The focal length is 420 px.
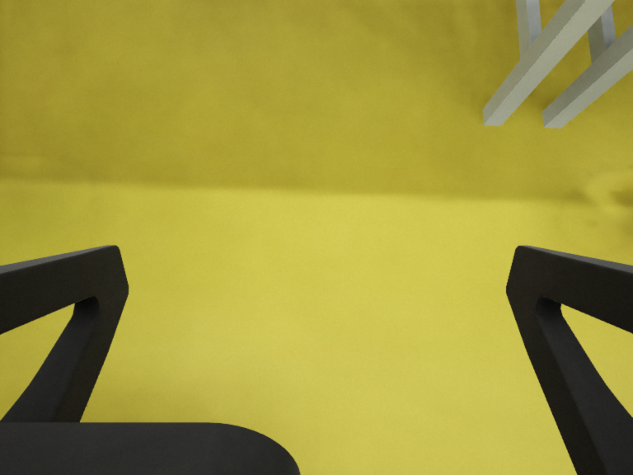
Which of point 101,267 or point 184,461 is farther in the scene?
point 101,267

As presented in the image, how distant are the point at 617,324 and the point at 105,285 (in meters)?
0.10

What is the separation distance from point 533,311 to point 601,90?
895mm

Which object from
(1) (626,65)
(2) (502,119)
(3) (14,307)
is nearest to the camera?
(3) (14,307)

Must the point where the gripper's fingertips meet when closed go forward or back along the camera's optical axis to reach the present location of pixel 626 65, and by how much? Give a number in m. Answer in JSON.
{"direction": "forward", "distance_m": 0.611}

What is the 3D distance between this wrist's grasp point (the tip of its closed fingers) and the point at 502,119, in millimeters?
934

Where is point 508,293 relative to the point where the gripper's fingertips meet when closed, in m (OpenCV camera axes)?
(0.050, 0.007, 0.001)

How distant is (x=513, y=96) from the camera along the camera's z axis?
32.46 inches

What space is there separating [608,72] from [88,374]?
913mm

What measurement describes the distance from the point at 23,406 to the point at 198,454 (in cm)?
7.8

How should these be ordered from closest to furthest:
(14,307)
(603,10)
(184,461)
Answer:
(184,461), (14,307), (603,10)

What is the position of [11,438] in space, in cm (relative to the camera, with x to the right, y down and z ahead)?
(-1.9, 1.3, 2.7)

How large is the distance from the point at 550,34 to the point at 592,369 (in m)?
0.76

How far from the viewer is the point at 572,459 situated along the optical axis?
85 mm

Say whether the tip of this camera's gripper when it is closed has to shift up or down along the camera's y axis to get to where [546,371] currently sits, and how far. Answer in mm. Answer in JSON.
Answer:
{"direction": "down", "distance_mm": 22}

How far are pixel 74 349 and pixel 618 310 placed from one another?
0.10m

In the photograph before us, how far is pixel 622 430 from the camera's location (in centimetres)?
8.0

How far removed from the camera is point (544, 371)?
0.09 m

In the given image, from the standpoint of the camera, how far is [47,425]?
1.08 inches

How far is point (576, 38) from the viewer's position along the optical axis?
0.66 m

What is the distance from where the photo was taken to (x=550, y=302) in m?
0.10

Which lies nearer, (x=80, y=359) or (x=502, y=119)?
(x=80, y=359)

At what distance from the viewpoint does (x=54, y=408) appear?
0.271 feet

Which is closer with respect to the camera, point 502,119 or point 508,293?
point 508,293

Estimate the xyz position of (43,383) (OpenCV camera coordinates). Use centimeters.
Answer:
(-5.5, 3.0, 8.6)

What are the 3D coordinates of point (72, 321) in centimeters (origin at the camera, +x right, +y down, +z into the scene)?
(-5.5, 1.9, 9.5)

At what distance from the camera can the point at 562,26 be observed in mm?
642
